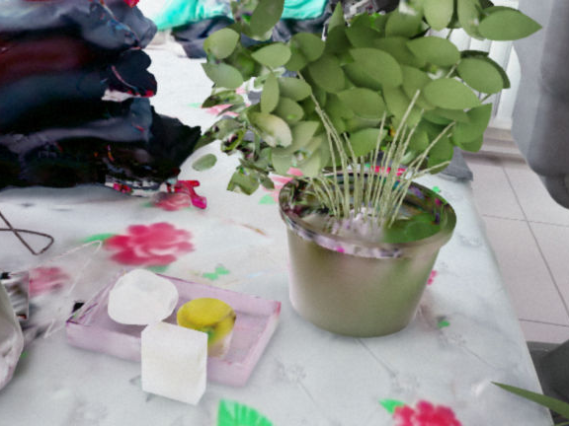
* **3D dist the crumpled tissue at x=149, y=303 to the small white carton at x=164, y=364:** 9.8 cm
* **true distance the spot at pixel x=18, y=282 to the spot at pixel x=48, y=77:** 33.5 cm
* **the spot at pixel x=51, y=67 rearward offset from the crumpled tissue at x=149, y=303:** 26.4 cm
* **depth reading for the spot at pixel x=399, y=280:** 75.1 cm
